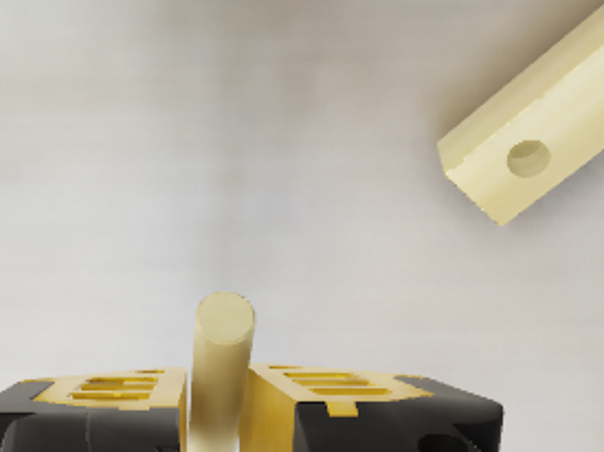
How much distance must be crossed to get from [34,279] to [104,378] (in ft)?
0.28

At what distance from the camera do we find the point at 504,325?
26.9 centimetres

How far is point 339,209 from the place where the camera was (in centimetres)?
25.2

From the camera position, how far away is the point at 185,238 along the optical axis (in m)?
0.26

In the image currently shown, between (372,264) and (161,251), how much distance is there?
0.05 meters

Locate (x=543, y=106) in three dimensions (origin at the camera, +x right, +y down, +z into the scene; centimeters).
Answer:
(4.4, -2.2, 22.5)

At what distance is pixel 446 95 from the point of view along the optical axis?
0.24 m

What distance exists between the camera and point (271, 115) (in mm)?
240

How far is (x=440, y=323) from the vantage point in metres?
0.27

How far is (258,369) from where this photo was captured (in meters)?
0.19

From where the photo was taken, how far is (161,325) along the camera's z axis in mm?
267

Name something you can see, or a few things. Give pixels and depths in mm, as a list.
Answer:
- wooden dowel (216,312): 174 mm
- light wooden holed bar (554,121): 227 mm

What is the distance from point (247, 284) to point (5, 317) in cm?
5.7

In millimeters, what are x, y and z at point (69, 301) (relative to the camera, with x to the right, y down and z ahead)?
(-53, 17, 263)
